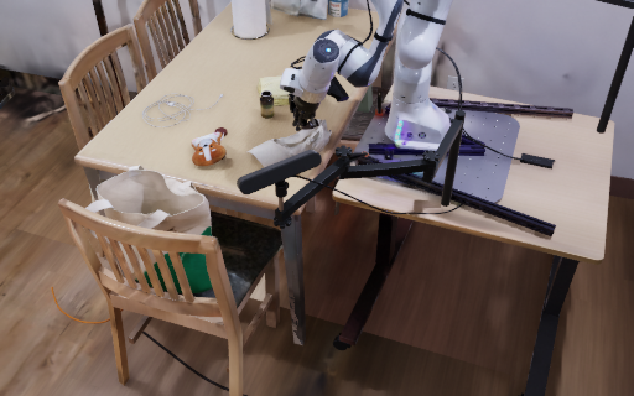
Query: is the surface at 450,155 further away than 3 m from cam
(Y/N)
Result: N
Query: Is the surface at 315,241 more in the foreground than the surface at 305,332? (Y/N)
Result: N
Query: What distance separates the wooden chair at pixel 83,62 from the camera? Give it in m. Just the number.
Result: 2.39
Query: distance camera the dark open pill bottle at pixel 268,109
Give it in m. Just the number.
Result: 2.24
